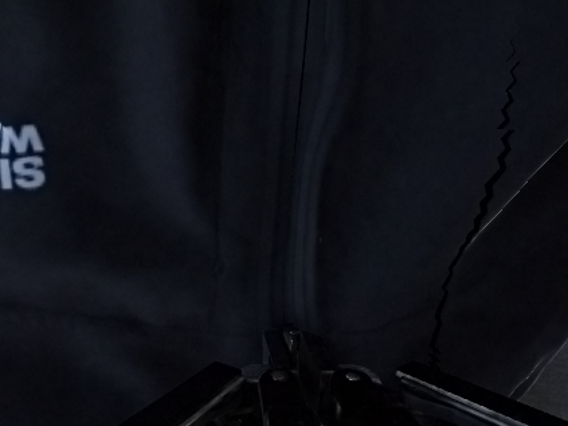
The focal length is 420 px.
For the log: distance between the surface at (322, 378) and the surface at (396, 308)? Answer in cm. 4.3 cm.
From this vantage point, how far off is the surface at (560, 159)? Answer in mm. 194 mm.
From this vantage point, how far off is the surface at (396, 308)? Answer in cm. 15.8 cm.
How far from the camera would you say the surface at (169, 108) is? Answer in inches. 5.5 in.
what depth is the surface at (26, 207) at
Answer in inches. 5.0 in.
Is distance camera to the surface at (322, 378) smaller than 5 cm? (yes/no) No.
